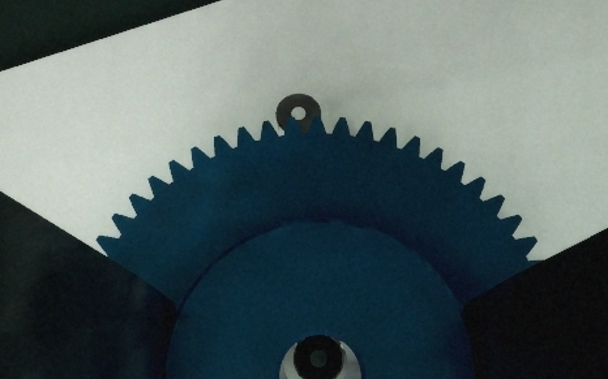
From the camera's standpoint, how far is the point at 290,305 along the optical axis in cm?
7.3

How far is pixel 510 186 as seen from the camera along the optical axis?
13.2 centimetres

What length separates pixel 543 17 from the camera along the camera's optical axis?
5.62 inches

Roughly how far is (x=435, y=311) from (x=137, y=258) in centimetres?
3.6

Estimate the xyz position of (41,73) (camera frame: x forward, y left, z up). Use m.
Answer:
(0.140, 0.053, 0.023)

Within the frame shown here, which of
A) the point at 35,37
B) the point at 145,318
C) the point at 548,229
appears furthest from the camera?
the point at 35,37

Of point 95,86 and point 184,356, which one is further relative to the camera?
point 95,86

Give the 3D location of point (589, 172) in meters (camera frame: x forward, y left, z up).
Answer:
(0.133, -0.055, 0.003)

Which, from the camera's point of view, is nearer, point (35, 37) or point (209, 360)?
point (209, 360)

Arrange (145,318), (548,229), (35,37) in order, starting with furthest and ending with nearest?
(35,37) → (548,229) → (145,318)

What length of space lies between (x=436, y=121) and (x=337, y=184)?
5.6cm

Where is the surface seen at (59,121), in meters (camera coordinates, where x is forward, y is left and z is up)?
(0.137, 0.048, 0.013)

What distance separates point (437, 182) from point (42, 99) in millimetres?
88

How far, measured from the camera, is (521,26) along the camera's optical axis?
14.2 cm

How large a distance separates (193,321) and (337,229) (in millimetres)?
18

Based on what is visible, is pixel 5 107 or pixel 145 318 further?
pixel 5 107

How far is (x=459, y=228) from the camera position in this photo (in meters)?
0.086

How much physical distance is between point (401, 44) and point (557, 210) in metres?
0.045

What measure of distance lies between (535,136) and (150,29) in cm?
8.0

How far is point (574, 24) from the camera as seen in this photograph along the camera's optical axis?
14.2 centimetres

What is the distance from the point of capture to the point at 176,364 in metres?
0.072

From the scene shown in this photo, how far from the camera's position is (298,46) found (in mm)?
141

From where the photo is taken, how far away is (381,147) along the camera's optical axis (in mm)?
87
